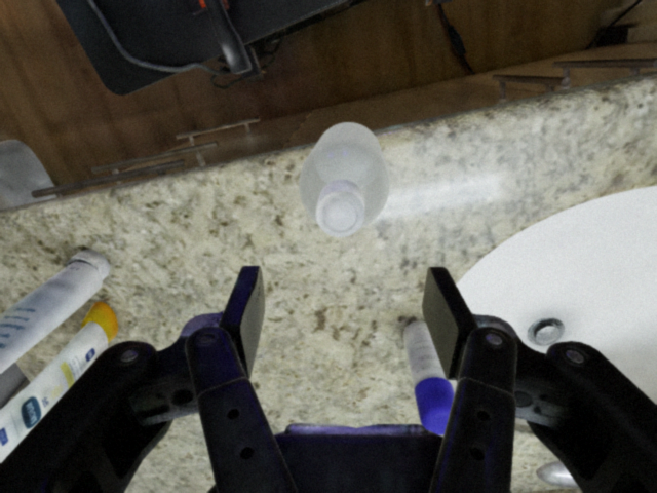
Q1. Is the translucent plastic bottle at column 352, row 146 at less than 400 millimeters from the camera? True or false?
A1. true

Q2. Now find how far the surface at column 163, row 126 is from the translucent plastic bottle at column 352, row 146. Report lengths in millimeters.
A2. 1135 millimeters

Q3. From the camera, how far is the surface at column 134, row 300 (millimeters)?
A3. 416 millimeters

